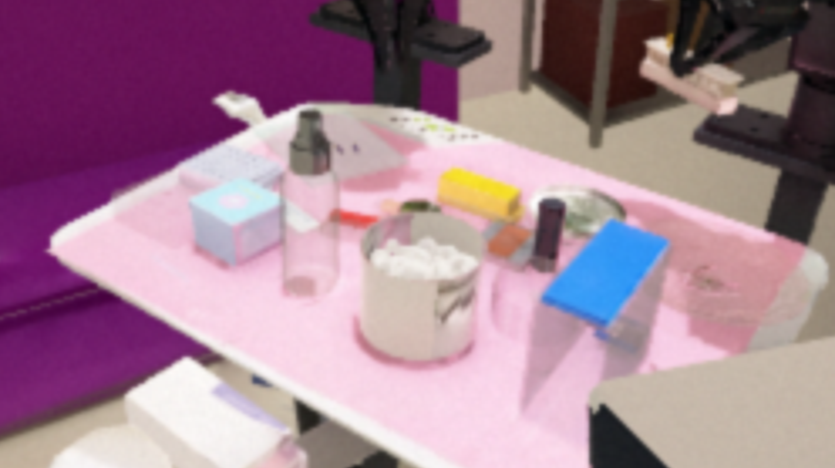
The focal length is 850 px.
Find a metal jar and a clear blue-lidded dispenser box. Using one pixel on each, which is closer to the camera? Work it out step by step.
Metal jar: pixel (449, 328), depth ≈ 49.6 cm
Clear blue-lidded dispenser box: pixel (611, 328), depth ≈ 41.3 cm
Comparison: 41.3 < 49.6
Closer to the camera: clear blue-lidded dispenser box
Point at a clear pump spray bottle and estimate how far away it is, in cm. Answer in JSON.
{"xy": [318, 277], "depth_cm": 53.9}
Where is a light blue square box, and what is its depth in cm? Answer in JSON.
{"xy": [247, 230], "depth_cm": 56.1}
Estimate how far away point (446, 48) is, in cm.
94.3
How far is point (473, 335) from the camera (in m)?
0.520
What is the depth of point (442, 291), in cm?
47.9
